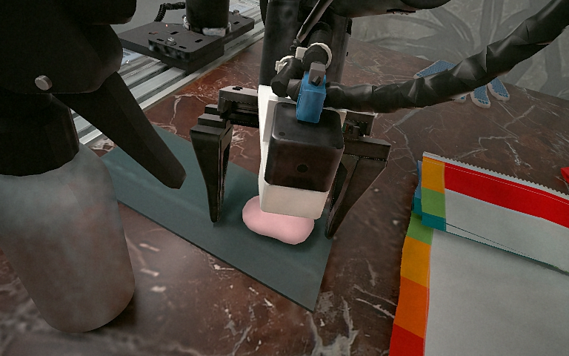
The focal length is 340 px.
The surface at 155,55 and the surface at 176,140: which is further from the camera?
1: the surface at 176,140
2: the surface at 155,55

2

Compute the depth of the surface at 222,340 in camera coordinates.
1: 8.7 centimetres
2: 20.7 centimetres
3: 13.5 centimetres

2

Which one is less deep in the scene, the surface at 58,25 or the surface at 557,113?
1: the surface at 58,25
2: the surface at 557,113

1

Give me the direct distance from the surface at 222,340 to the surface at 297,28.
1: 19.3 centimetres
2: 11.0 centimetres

1

